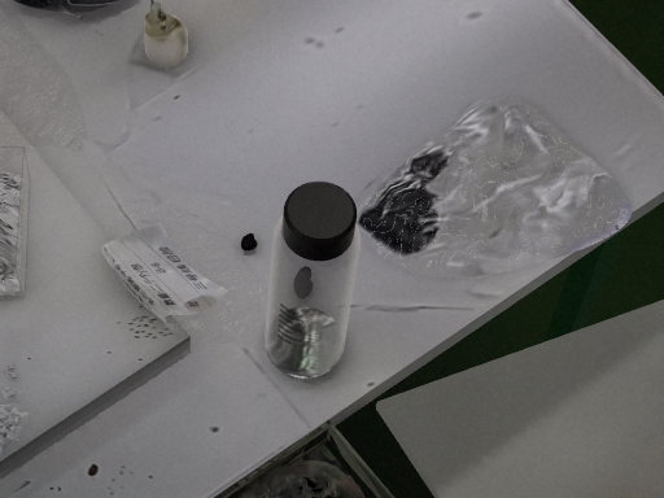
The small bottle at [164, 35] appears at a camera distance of 1.80 m.
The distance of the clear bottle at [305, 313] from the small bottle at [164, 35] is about 0.38 m.
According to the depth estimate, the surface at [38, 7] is 1.84 m from the camera.
